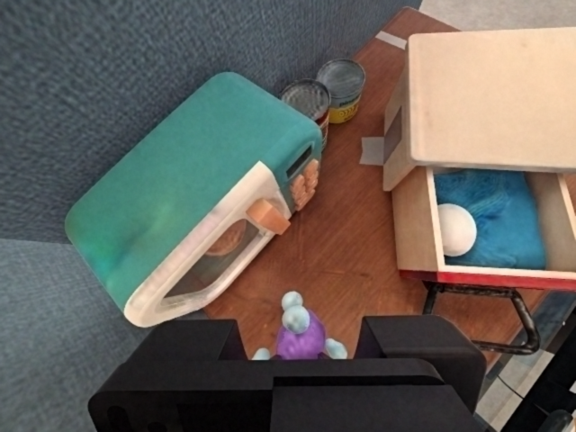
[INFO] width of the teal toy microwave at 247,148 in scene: 0.190 metres
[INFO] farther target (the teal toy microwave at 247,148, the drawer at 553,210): the drawer
